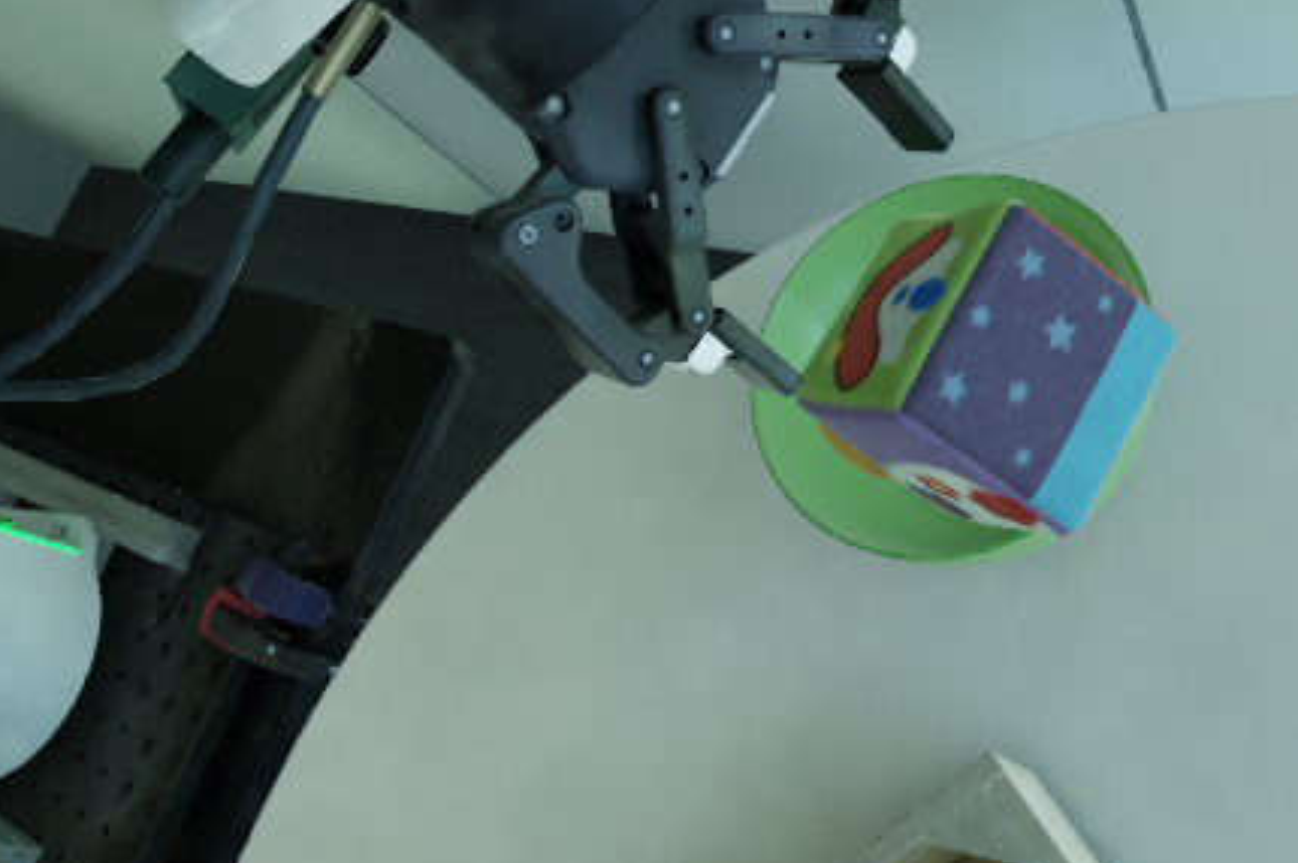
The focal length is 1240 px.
Jaw opening for the colourful cube located at (922,363)?
0.102 m
